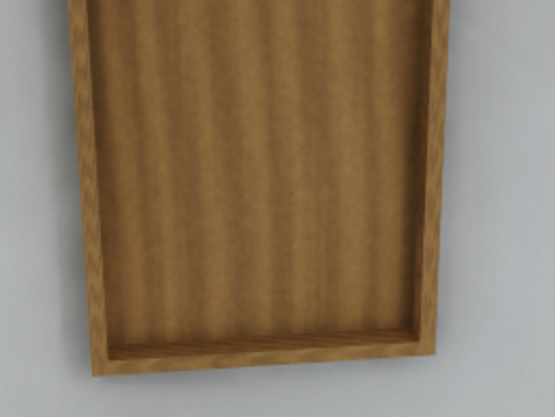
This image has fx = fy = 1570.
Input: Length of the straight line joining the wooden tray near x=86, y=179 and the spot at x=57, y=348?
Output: Around 104 millimeters.
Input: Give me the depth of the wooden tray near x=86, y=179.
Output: It's 730 millimeters away.
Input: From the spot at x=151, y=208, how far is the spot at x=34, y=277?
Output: I get 69 millimeters.
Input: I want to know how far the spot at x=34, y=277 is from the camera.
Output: Approximately 773 millimeters.
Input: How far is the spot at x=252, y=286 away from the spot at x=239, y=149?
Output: About 72 millimeters apart.
